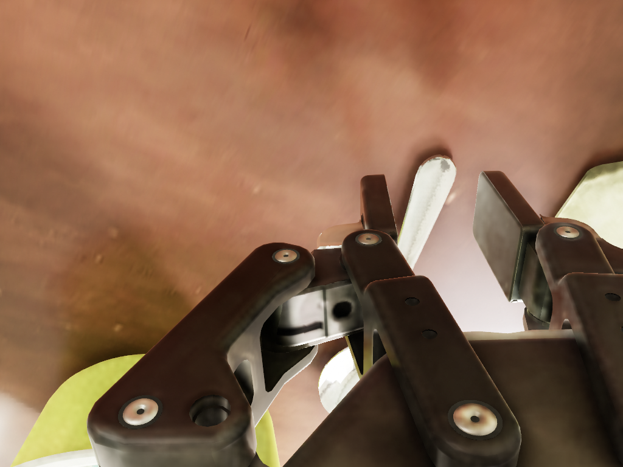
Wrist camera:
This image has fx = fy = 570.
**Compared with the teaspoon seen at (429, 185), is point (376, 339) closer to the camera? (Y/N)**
Y.

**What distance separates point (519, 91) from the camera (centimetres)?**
Around 16.8 cm.

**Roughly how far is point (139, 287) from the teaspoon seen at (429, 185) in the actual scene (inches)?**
Around 4.4 in.

